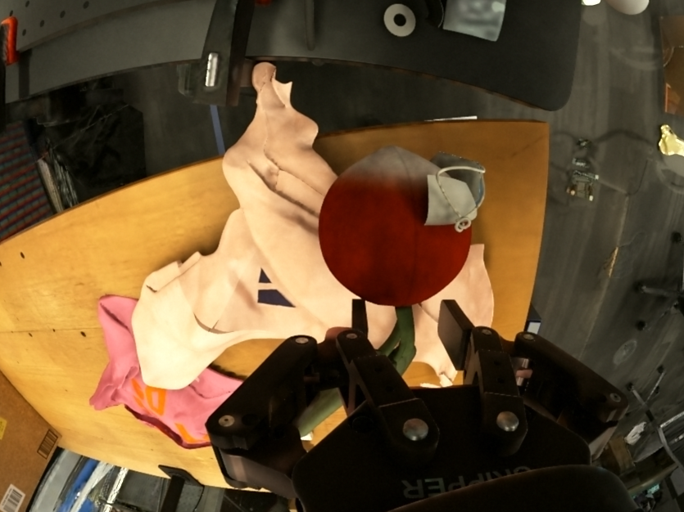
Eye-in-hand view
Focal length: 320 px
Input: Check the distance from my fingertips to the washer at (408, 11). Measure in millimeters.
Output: 177 mm
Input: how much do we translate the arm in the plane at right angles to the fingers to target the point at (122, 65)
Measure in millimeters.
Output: left by 185 mm, up by 163 mm
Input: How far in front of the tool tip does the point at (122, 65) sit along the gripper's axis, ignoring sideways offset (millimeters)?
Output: 32 mm
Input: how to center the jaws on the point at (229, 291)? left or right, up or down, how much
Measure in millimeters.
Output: left by 105 mm, up by 1 mm
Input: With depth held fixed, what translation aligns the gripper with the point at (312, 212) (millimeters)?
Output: left by 52 mm, up by 49 mm
